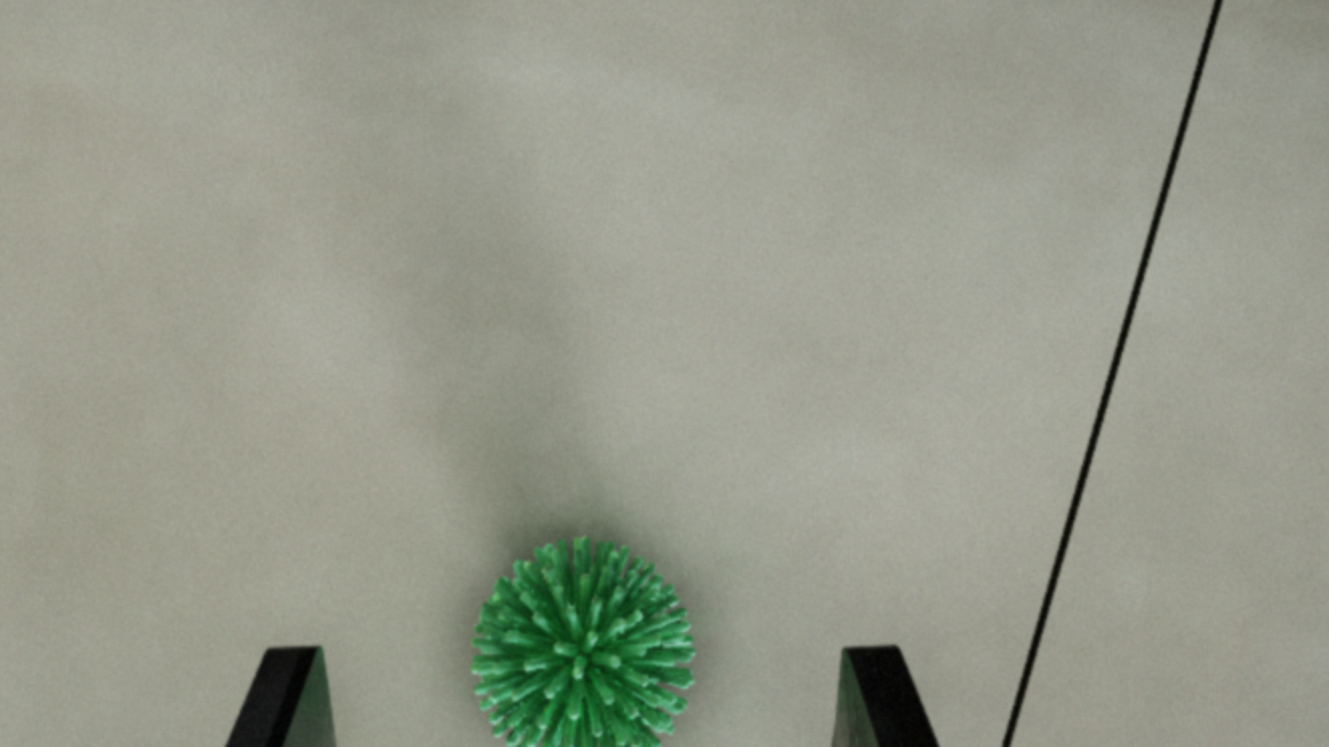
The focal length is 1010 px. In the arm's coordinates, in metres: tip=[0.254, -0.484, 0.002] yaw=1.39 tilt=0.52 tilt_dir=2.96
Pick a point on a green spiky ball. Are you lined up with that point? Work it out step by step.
Green spiky ball: at (595, 679)
Where the gripper would land: (583, 603)
Error right in the picture ≈ 0.002 m
Error up in the picture ≈ -0.012 m
Picture right, in the arm's axes = (cos(yaw), sin(yaw)) = (cos(1.39), sin(1.39)) = (0.180, 0.984)
Picture up, in the arm's axes = (-sin(yaw), cos(yaw)) = (-0.984, 0.180)
Move = error right * picture right + error up * picture up = 0.002 * (0.180, 0.984) + (-0.012) * (-0.984, 0.180) = (0.012, 0.000) m
New position = tip + move = (0.254, -0.484) + (0.012, 0.000) = (0.266, -0.484) m
Distance to move = sqrt(0.012^2 + 0.000^2) = 0.012 m
Lined up (within 0.02 m)? 0.012 < 0.02, so yes
